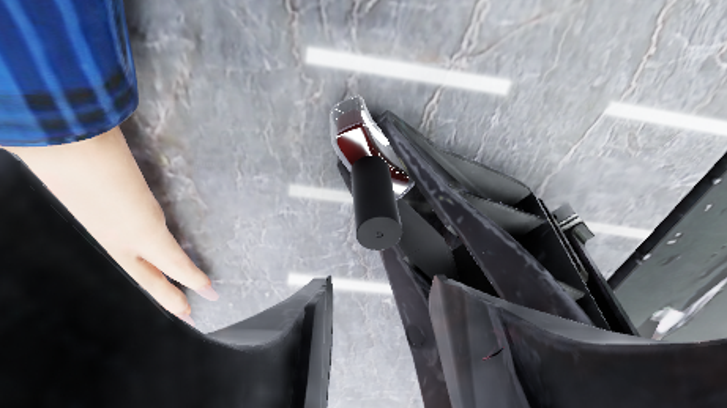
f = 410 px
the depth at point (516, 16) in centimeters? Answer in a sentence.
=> That's 15.2 cm.
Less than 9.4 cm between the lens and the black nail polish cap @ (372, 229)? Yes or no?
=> No.
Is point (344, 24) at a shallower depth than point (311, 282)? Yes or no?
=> No.
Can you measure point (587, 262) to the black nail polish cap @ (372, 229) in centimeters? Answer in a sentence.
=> My estimate is 9.4 cm.
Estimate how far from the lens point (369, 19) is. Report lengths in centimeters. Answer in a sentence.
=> I'd estimate 15.0 cm.
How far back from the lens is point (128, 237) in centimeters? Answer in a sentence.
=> That's 16.8 cm.
